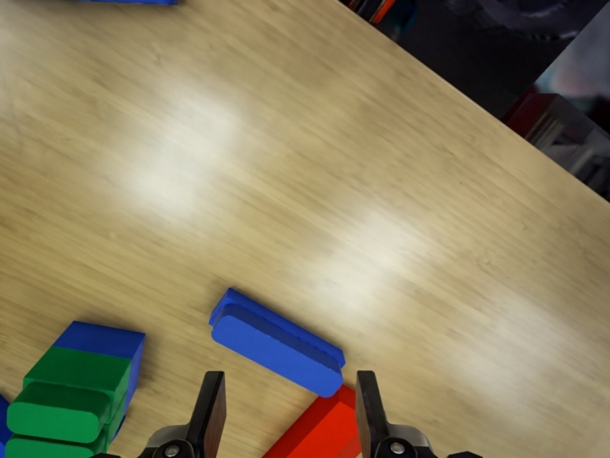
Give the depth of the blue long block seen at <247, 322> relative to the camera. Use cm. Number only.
32.8
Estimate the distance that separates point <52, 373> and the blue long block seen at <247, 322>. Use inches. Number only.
5.7
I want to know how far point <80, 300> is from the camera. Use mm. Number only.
352
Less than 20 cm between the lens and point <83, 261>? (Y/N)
N
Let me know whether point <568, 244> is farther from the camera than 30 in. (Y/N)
N
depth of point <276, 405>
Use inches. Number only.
15.9
